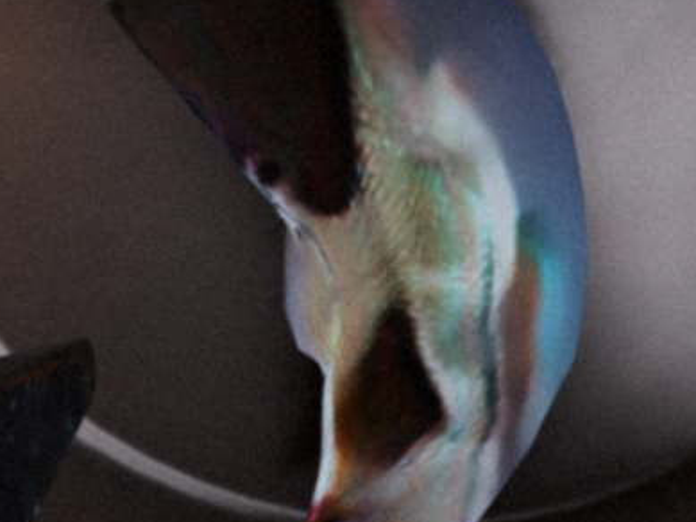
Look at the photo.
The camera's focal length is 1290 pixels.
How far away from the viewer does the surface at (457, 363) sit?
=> approx. 0.21 m
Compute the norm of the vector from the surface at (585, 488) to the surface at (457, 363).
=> approx. 0.06 m
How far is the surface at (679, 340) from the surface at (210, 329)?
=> approx. 0.09 m
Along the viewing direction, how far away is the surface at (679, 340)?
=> approx. 0.23 m
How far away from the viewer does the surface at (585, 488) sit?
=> approx. 0.26 m
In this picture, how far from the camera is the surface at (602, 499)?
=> approx. 0.26 m
